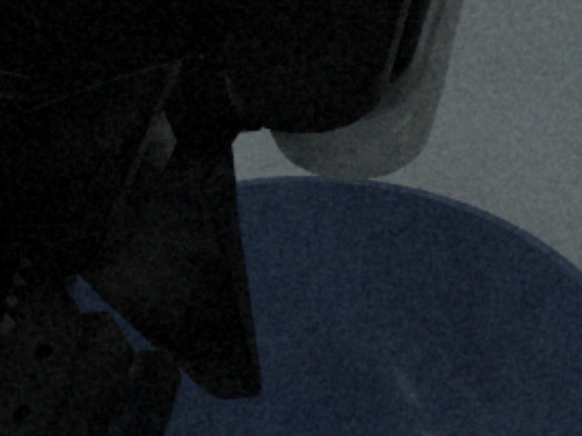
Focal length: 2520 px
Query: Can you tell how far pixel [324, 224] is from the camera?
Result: Somewhere near 61.5 centimetres.
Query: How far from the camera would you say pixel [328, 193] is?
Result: Looks like 61.1 centimetres.
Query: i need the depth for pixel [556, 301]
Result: 59.2 centimetres from the camera.
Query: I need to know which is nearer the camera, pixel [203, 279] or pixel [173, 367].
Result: Pretty sure it's pixel [173, 367].
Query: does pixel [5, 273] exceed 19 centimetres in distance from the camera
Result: Yes
